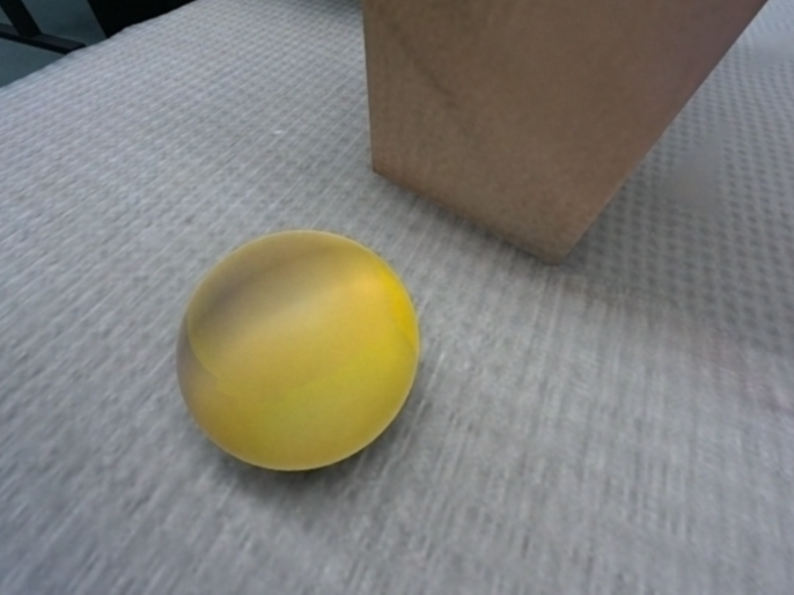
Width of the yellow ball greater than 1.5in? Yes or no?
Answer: Yes.
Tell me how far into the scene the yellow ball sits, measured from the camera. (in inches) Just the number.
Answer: 3.4
